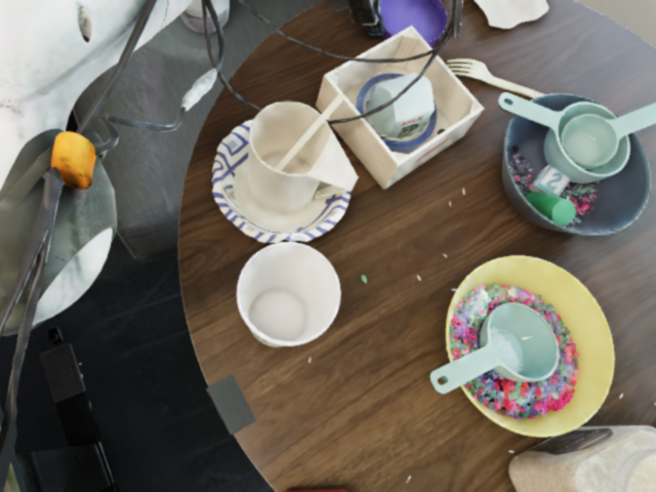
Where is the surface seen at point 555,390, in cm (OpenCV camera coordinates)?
(23.0, 14.6, 57.7)

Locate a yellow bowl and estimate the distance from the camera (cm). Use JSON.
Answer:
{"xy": [588, 335], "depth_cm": 59.1}

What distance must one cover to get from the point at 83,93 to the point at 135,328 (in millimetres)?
629

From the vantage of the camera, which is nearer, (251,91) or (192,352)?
(251,91)

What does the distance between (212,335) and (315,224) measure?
0.517 feet

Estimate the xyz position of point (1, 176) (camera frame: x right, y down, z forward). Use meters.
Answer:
(-0.153, -0.032, 0.262)

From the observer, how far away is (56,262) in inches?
10.86

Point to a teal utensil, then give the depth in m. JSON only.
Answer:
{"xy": [603, 134], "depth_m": 0.669}

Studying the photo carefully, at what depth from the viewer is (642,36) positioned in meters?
1.247

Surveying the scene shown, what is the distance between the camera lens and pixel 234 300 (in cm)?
58.6

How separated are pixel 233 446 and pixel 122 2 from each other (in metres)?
1.390

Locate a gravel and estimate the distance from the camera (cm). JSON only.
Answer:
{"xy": [569, 363], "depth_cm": 59.0}

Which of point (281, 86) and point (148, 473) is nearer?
point (281, 86)

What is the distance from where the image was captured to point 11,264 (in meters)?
0.264

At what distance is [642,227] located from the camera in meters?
0.702

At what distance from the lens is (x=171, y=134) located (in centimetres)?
140.3

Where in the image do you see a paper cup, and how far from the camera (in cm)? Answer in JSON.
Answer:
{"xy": [309, 303], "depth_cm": 56.8}

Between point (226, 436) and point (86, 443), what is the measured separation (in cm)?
34.5

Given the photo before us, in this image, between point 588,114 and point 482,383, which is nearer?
point 482,383

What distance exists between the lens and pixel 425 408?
58.6cm

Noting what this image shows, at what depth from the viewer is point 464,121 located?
630mm

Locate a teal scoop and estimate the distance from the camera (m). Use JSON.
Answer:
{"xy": [517, 346], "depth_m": 0.600}
